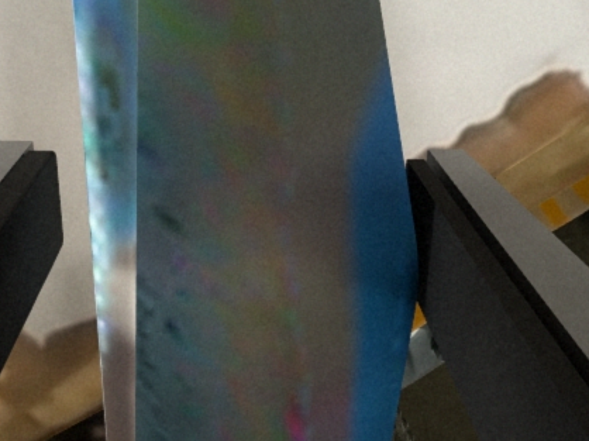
How far away from the viewer does point x=348, y=3 sit?
60 millimeters.
Give me the range from the camera to point x=278, y=440.
70 millimeters.
What distance separates point x=85, y=51 from the camera?
65 millimeters.
What's the camera's distance to point x=126, y=130?
67 millimeters.
distance camera point x=326, y=140
62 millimeters.
